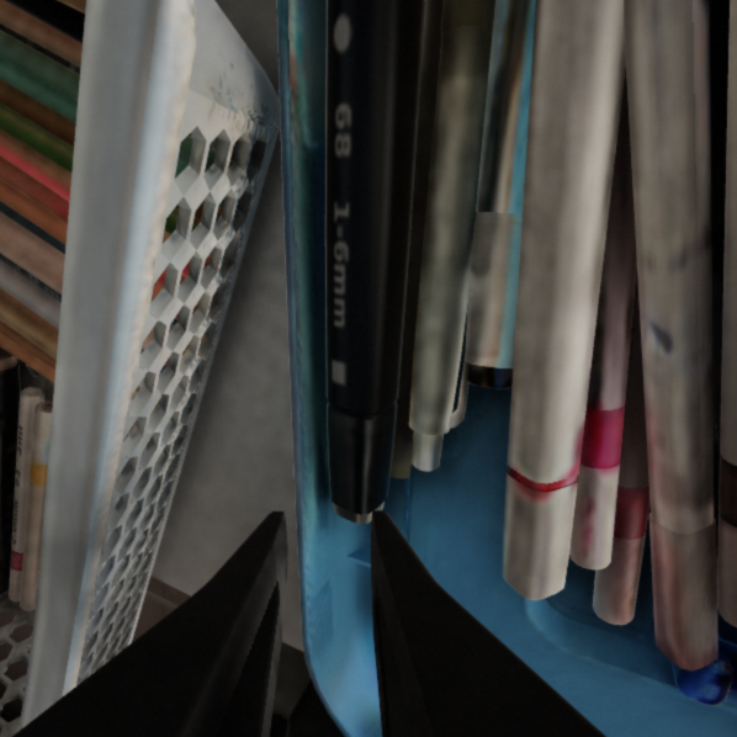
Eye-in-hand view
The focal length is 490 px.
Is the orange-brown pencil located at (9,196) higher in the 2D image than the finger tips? Yes.
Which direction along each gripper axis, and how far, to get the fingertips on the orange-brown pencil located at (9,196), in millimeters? Move 105 millimeters left, 62 millimeters up and 89 millimeters forward.
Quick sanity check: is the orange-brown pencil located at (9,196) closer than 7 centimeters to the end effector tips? no
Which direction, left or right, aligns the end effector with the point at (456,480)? Looks like right.
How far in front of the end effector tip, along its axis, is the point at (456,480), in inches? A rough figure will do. Still 1 inch.
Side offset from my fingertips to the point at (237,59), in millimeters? It's 17 millimeters left.
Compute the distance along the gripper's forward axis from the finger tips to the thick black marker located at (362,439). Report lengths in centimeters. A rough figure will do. Still 2 centimeters.
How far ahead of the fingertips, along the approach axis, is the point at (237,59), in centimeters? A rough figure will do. 3 centimeters.
